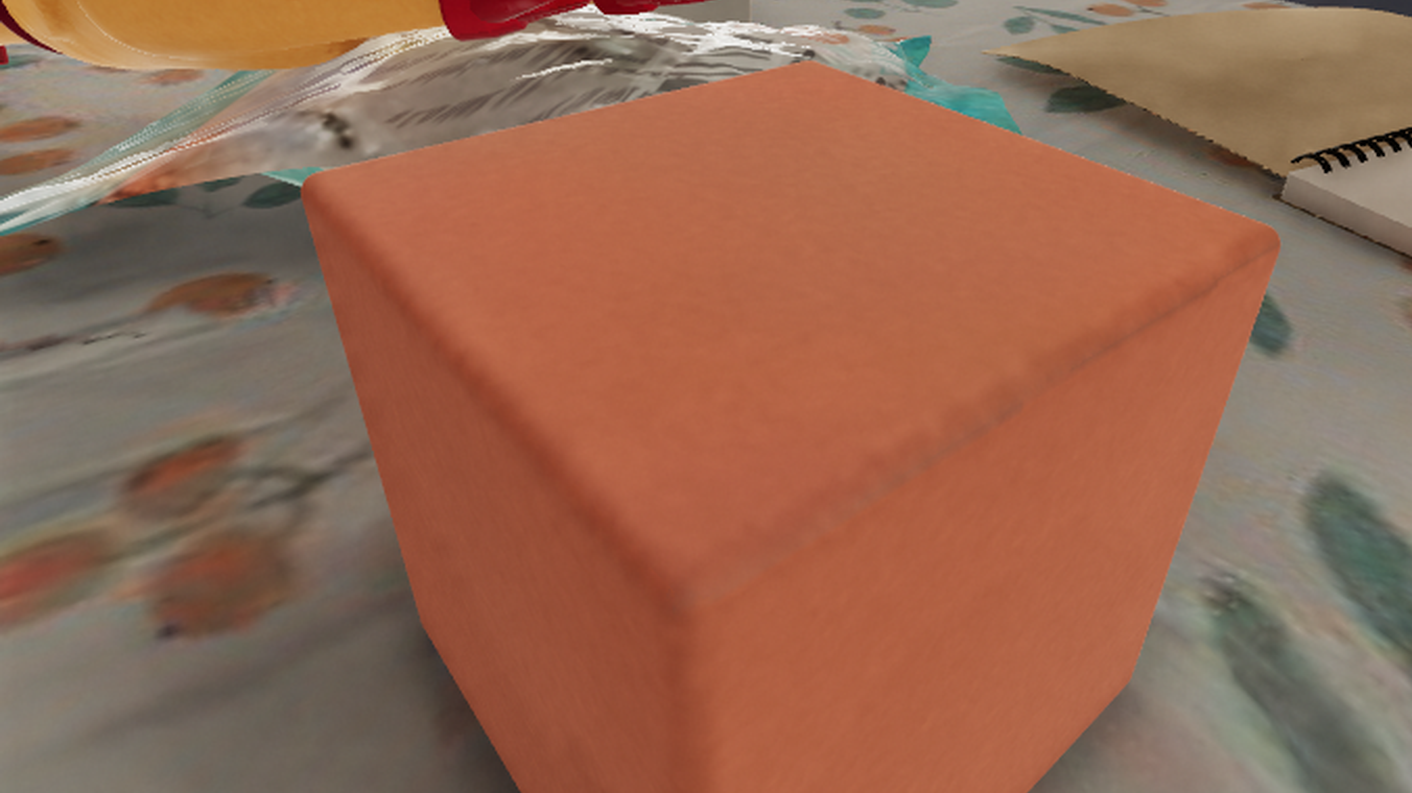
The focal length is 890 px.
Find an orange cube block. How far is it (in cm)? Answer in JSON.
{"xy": [805, 535], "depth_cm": 5.2}
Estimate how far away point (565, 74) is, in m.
0.21
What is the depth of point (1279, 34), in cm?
38.3
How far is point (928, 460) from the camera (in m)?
0.06
